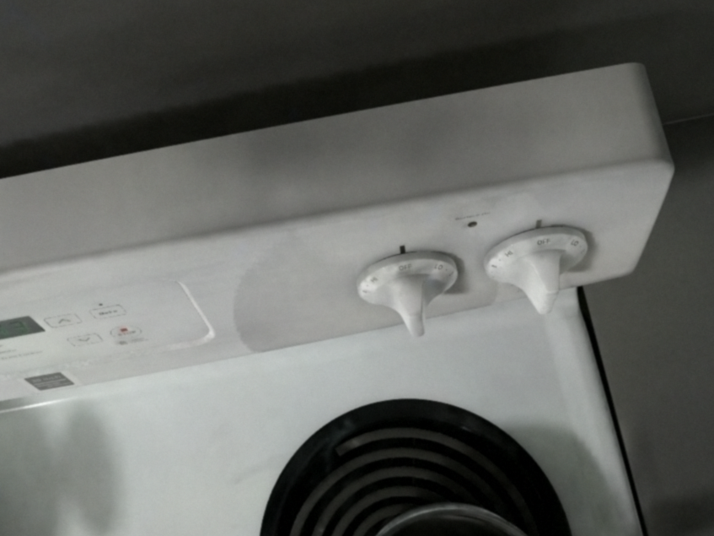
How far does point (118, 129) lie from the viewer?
1.620 feet

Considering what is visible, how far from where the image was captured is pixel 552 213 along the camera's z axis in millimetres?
445

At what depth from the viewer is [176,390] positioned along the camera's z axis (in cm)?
68.8

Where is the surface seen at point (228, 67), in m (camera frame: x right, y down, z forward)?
(-0.069, -0.108, 0.445)

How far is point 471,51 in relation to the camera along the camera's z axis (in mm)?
490

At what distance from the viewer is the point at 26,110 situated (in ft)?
1.458

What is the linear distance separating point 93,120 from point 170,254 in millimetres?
112

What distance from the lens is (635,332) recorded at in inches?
26.51

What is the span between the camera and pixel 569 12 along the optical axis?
46.6cm

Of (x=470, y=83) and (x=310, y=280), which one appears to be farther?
(x=470, y=83)

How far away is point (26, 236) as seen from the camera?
419mm

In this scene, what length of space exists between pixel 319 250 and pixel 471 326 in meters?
0.273

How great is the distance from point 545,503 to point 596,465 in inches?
1.86

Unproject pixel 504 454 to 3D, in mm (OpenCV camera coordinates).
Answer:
(112, 142, 662)

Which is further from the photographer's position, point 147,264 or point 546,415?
point 546,415

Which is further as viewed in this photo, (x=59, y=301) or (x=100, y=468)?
(x=100, y=468)

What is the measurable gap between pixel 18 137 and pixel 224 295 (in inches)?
6.00
